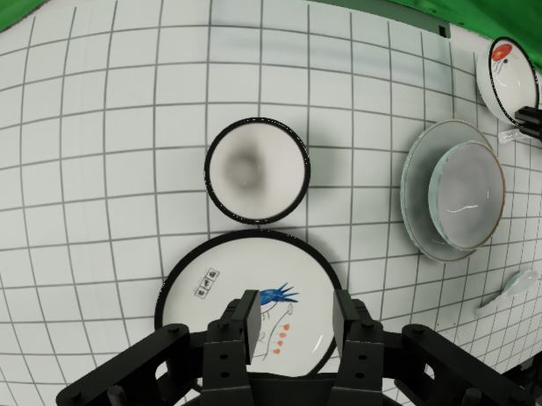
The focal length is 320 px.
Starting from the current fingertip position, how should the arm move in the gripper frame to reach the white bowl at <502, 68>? In the tool frame, the white bowl at <502, 68> is offset from the fingertips by 26.6 cm right, 22.2 cm up and 21.2 cm forward.
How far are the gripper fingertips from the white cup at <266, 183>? The gap between the jaw tips and the white cup at <266, 183> is about 14.7 cm.
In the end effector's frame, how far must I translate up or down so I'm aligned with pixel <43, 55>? The gripper's vertical error to pixel <43, 55>, expressed in its own frame, is 19.8 cm up.
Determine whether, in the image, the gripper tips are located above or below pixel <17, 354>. The gripper tips appear above pixel <17, 354> in the image.
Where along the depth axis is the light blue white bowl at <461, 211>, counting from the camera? The camera is separated from the light blue white bowl at <461, 211> by 35.5 cm.
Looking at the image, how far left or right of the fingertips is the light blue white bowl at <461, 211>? The TCP must translate sideways to align with the light blue white bowl at <461, 211>, by 19.9 cm right.
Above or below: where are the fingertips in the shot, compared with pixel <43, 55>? In the shot, the fingertips are below pixel <43, 55>.
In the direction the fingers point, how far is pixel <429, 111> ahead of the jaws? For the fingertips to be even with pixel <429, 111>, the arm must advance 20.9 cm.
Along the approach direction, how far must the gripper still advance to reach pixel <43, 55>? Ignoring sideways offset, pixel <43, 55> is ahead of the fingertips along the gripper's axis by 8.0 cm.
